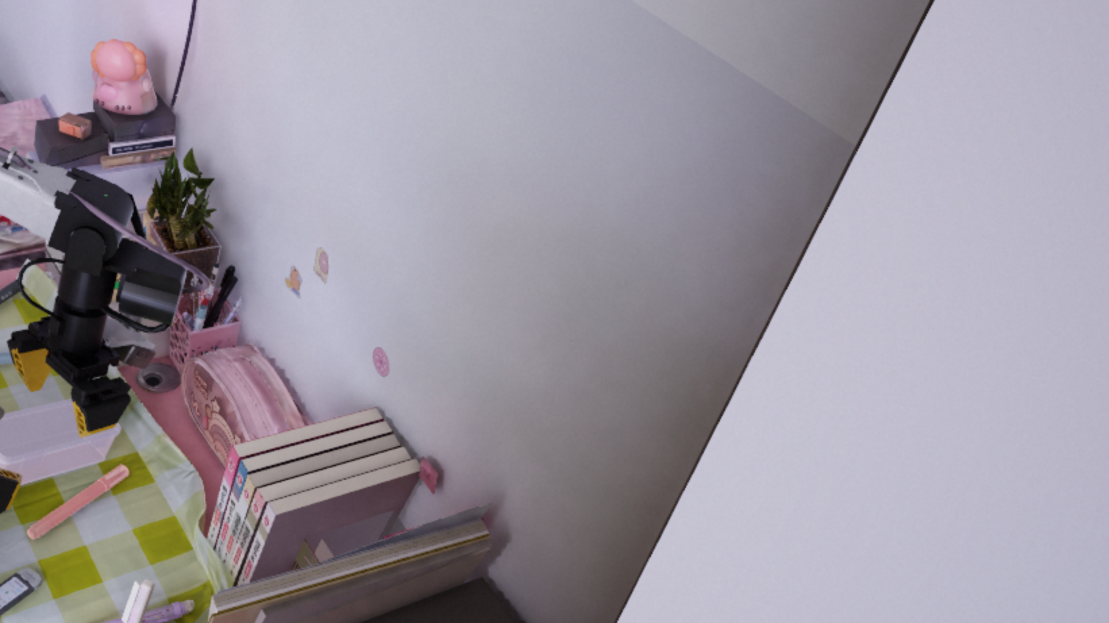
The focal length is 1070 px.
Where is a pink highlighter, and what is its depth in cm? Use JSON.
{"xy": [93, 492], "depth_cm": 124.4}
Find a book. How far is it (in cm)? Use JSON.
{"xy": [300, 516], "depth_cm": 103.1}
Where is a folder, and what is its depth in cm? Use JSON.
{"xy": [319, 597], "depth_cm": 86.5}
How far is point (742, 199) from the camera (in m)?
0.690
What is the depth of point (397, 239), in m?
1.044
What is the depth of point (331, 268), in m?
1.169
